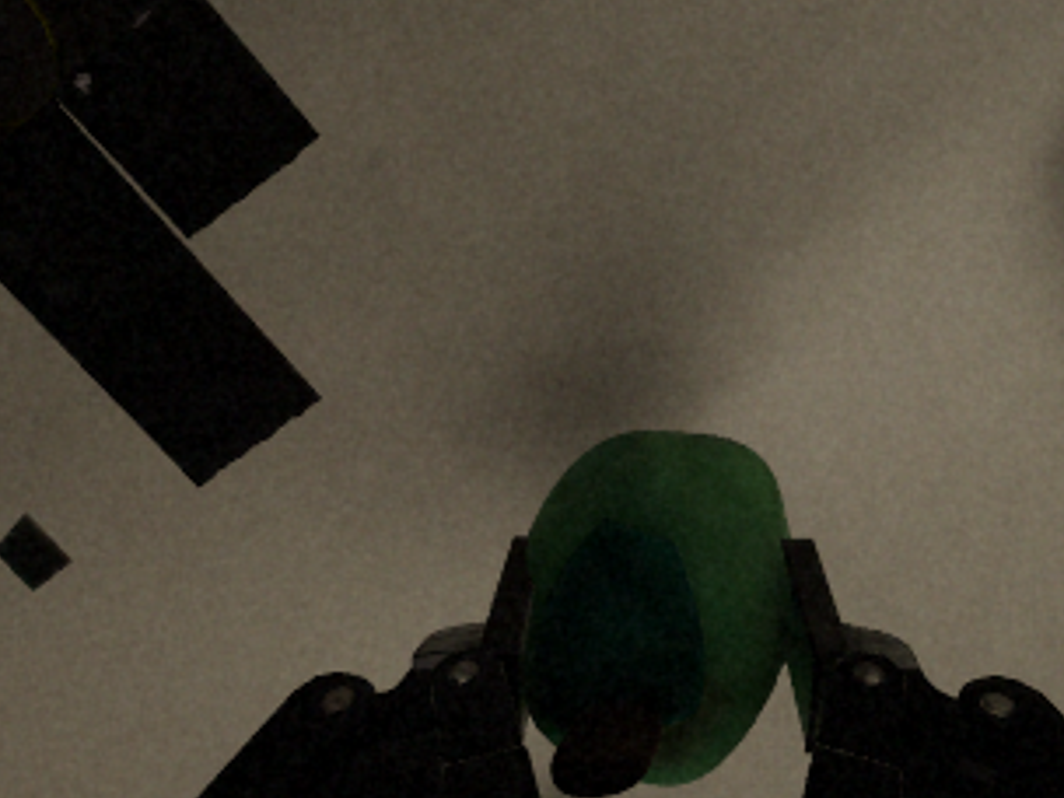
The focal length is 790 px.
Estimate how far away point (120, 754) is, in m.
0.268
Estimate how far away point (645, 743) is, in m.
0.113
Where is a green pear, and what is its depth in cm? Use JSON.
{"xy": [649, 551], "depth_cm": 14.0}
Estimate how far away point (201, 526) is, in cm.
24.8
